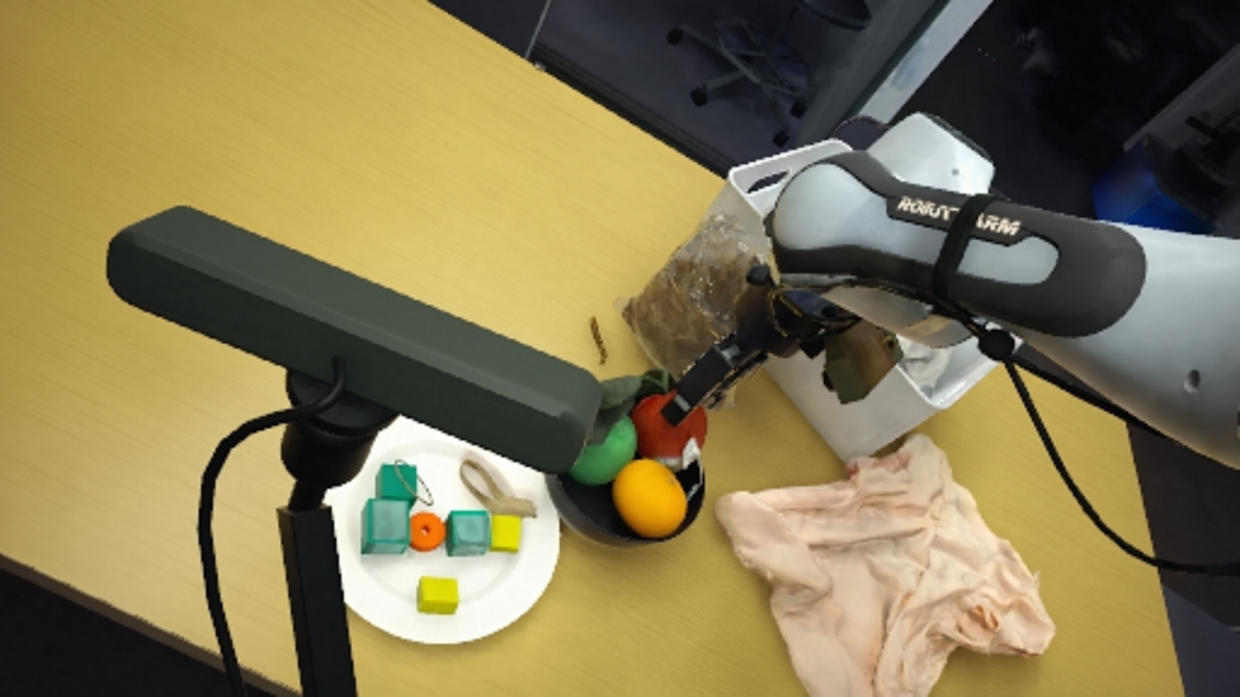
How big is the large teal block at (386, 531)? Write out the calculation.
Actual span ≈ 4.7 cm
Edge pixels: (386, 498), (386, 554)
Apparent span = 554 - 498 = 56 px
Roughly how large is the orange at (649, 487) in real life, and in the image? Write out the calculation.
Actual span ≈ 7.2 cm
Edge pixels: (649, 459), (649, 536)
Apparent span = 536 - 459 = 77 px
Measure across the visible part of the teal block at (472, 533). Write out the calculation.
Actual span ≈ 4.0 cm
Edge pixels: (445, 533), (491, 533)
Apparent span = 491 - 445 = 46 px
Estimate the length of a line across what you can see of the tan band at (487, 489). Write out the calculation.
Actual span ≈ 7.9 cm
Edge pixels: (460, 470), (528, 517)
Apparent span = √((528 - 460)² + (517 - 470)²) = 83 px
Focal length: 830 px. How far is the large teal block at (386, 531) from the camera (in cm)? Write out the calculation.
Depth = focal length × actual span / apparent span = 830 × 4.7 / 56 = 69.7 cm
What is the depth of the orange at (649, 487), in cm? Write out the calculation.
Depth = focal length × actual span / apparent span = 830 × 7.2 / 77 = 77.6 cm
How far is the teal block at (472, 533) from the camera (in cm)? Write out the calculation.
Depth = focal length × actual span / apparent span = 830 × 4.0 / 46 = 72.2 cm
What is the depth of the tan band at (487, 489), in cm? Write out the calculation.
Depth = focal length × actual span / apparent span = 830 × 7.9 / 83 = 79.0 cm
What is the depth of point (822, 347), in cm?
71.5
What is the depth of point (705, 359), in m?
0.720
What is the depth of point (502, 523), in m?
0.774
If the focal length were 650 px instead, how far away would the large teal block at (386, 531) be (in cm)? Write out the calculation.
Depth = focal length × actual span / apparent span = 650 × 4.7 / 56 = 54.6 cm
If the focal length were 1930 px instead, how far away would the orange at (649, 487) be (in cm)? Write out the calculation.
Depth = focal length × actual span / apparent span = 1930 × 7.2 / 77 = 180.5 cm
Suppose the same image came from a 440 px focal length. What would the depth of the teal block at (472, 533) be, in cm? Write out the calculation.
Depth = focal length × actual span / apparent span = 440 × 4.0 / 46 = 38.3 cm
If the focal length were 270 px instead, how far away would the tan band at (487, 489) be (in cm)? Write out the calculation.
Depth = focal length × actual span / apparent span = 270 × 7.9 / 83 = 25.7 cm
